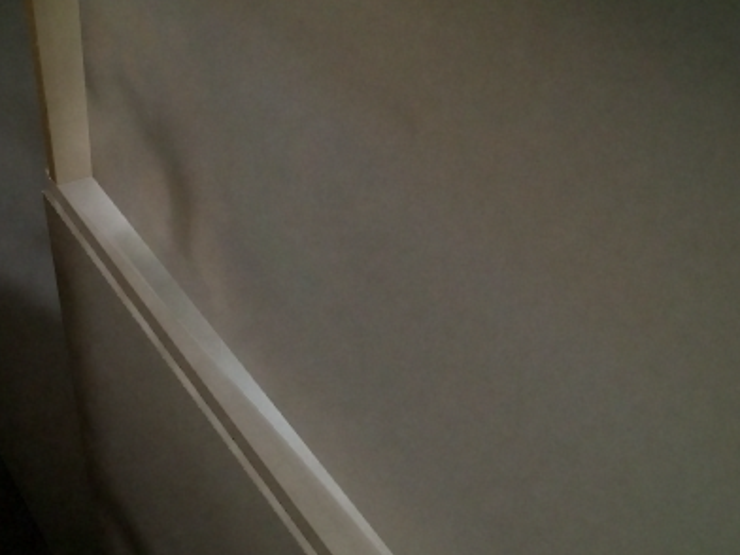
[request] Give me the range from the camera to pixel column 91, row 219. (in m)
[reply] 0.40 m
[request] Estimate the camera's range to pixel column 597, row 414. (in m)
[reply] 0.18 m
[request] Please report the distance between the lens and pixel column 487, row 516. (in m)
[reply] 0.24 m
